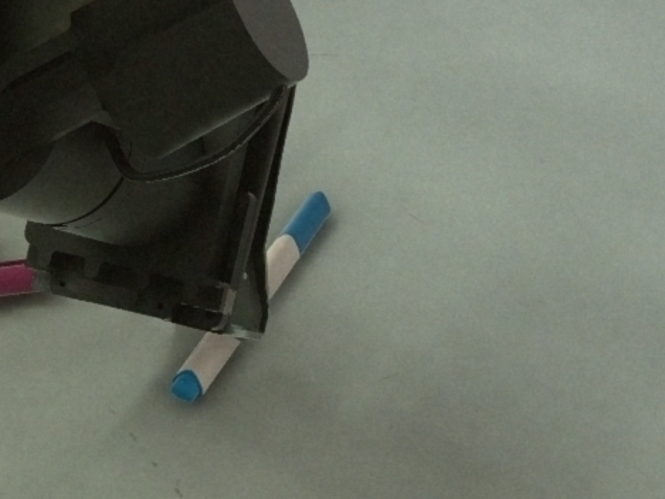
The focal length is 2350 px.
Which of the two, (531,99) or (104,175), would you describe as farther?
(531,99)

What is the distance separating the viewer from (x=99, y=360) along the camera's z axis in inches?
36.02

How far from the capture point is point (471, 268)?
96.8 cm

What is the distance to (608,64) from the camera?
1070mm

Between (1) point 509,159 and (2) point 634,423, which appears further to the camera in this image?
(1) point 509,159

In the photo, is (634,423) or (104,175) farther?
(634,423)

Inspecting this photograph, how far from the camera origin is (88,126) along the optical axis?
74.4cm

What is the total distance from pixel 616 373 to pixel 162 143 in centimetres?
27.2

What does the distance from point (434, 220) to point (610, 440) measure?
0.438 ft

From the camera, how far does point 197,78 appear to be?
2.341ft

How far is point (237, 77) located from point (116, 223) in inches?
3.99

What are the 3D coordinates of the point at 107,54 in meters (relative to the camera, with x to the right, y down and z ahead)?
(-0.069, -0.060, 0.718)

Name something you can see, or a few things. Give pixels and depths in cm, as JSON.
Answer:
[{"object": "white pen", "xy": [199, 376], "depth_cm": 90.0}]

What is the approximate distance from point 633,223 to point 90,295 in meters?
0.267

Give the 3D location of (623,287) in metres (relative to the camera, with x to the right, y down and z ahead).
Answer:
(0.120, 0.015, 0.968)

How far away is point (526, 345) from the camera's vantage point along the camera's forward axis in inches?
37.01

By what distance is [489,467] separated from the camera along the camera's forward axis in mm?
893

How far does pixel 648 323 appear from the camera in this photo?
0.954m
